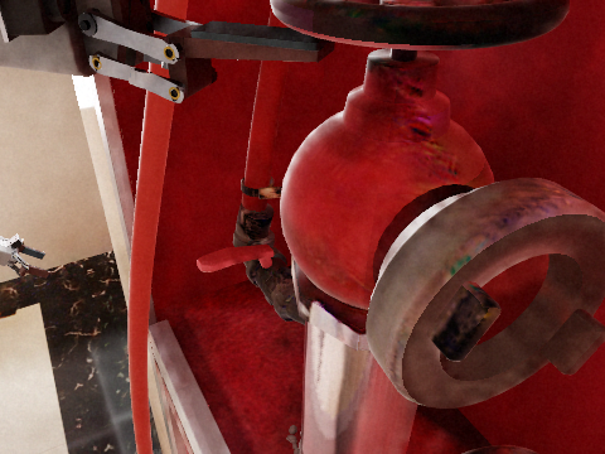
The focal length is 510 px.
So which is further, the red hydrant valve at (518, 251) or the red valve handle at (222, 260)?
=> red valve handle
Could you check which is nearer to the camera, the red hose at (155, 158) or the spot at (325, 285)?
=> spot at (325, 285)
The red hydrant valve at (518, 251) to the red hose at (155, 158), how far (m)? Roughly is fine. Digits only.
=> 0.27
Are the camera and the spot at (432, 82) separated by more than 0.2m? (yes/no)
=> yes
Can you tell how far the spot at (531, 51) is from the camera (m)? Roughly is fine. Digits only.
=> 0.31
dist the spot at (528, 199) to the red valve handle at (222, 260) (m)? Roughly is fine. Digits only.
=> 0.27
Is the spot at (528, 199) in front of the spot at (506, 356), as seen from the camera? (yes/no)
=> yes
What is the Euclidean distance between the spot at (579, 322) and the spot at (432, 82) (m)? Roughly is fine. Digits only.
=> 0.12
